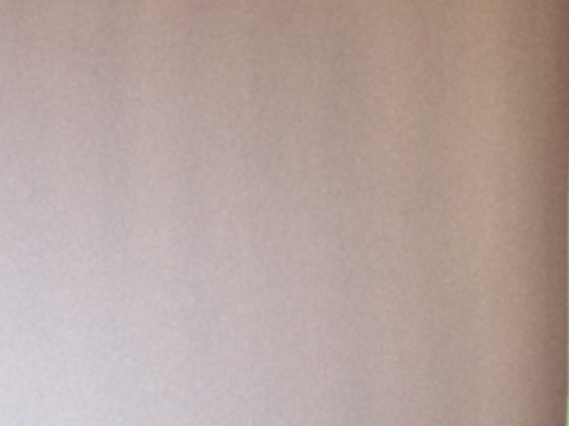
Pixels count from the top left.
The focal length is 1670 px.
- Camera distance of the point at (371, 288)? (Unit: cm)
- 10.8 cm
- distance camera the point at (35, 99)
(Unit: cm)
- 11.2 cm
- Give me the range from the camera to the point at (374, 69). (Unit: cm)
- 10.9 cm
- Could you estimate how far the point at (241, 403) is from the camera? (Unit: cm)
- 10.9 cm
